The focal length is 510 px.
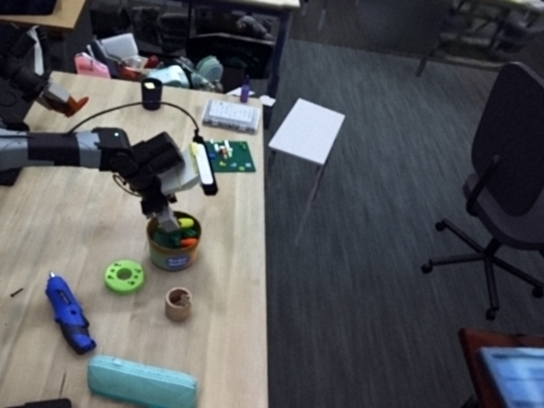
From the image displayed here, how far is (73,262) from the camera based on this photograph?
1253 millimetres

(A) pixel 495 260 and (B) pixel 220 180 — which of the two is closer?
(B) pixel 220 180

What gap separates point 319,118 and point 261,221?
1.121 meters

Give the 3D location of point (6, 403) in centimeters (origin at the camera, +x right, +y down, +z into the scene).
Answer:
(-50.7, 38.1, 98.5)

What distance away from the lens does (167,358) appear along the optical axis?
1.112 m

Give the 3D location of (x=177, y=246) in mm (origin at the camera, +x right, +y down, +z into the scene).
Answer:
(-232, 105, 1257)

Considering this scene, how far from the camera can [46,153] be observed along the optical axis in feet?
3.022

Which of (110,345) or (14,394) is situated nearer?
(14,394)

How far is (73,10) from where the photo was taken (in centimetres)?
237.4

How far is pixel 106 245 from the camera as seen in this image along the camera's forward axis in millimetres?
1309

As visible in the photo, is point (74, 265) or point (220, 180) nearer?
point (74, 265)

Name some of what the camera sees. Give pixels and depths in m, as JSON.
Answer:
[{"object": "lime green round disc", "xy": [126, 286], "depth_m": 1.204}, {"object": "blue electric screwdriver", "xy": [76, 337], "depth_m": 1.072}, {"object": "teal pouch", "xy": [137, 382], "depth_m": 0.991}, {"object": "clear plastic parts box", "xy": [239, 113], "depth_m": 1.799}]

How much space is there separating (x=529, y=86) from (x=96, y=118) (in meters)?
1.575

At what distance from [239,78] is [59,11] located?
34.63 inches

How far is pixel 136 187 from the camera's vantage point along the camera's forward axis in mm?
1059

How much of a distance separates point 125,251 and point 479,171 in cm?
169.7

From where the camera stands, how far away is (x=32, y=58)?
1.329m

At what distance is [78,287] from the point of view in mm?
1203
